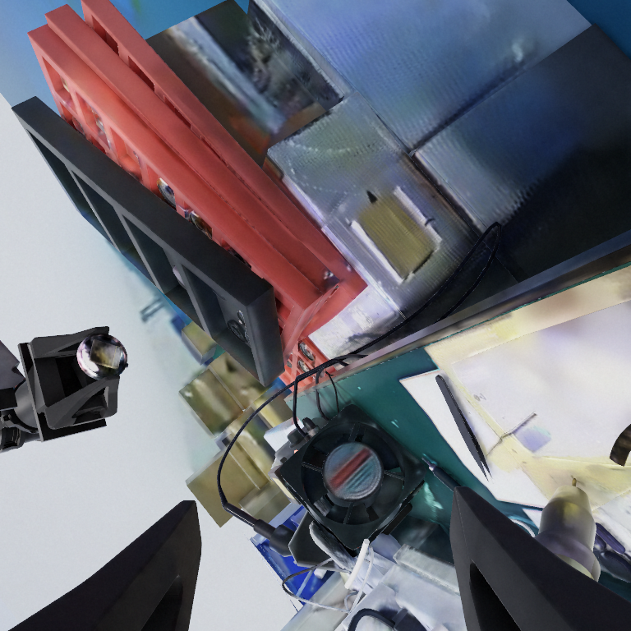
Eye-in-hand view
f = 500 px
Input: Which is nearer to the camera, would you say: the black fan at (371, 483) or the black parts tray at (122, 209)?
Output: black fan
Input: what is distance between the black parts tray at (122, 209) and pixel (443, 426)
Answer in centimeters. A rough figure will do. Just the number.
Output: 51
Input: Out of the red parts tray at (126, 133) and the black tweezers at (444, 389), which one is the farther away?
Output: red parts tray
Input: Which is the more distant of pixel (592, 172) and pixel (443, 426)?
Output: pixel (592, 172)
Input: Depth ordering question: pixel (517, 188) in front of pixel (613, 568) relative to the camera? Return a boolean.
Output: False
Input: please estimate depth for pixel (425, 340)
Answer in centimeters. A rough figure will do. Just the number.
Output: 39
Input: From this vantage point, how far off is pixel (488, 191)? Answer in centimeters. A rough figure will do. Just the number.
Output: 69
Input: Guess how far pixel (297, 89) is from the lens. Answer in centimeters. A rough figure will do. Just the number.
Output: 76
